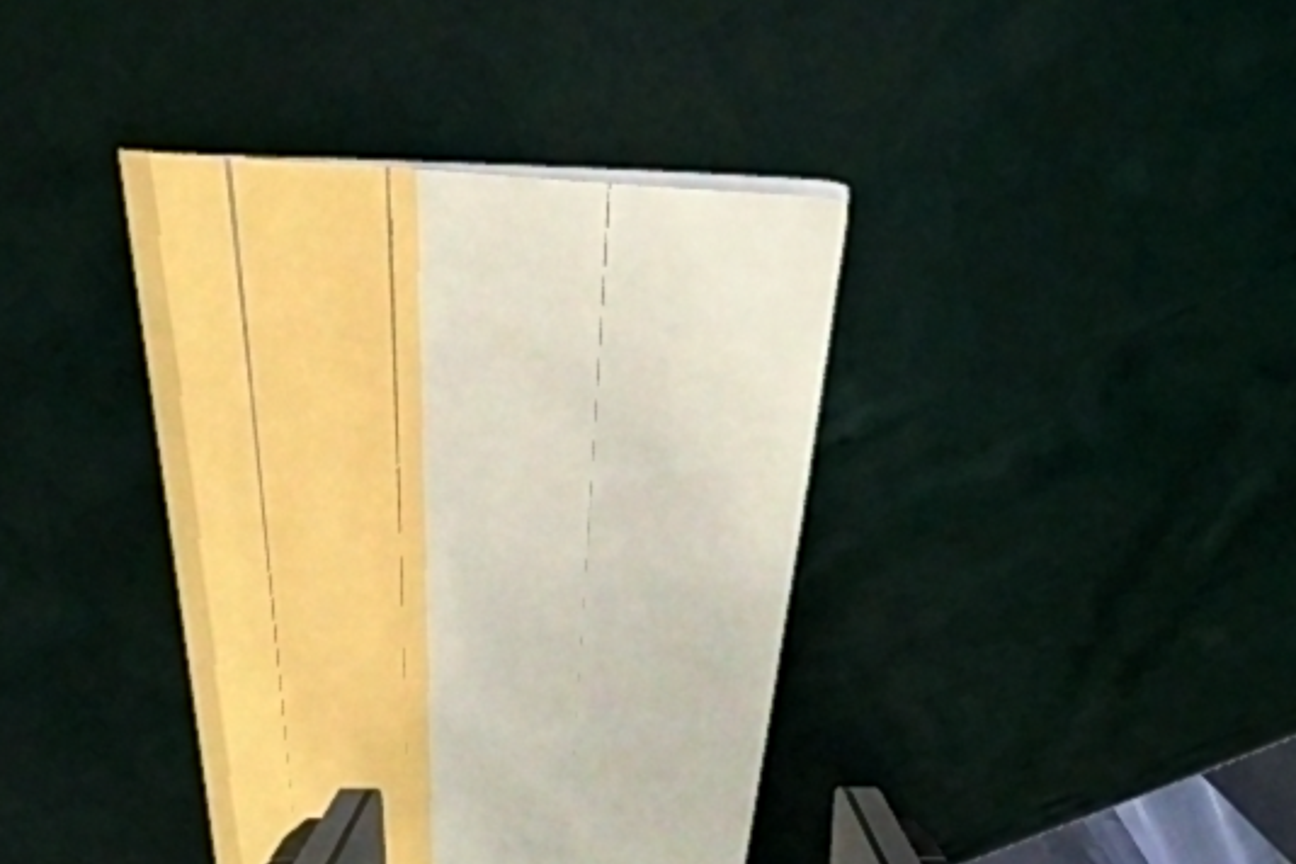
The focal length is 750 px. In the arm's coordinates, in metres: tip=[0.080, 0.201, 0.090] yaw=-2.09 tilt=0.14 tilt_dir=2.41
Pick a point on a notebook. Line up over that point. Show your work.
Notebook: pixel (520, 370)
Where the gripper would land: (616, 672)
Offset right in the image ~ -0.021 m
Offset up in the image ~ 0.080 m
Image right, in the arm's axes = (cos(yaw), sin(yaw)) = (cos(-2.09), sin(-2.09)) = (-0.496, -0.868)
Image up, in the arm's axes = (-sin(yaw), cos(yaw)) = (0.868, -0.496)
Move = offset right * image right + offset up * image up = -0.021 * (-0.496, -0.868) + 0.080 * (0.868, -0.496) = (0.080, -0.021) m
Target = tip + move = (0.080, 0.201) + (0.080, -0.021) = (0.160, 0.180) m
Distance to move = sqrt(0.080**2 + (-0.021)**2) = 0.083 m
Already lined up (within 0.02 m)? 0.083 >= 0.02, so no
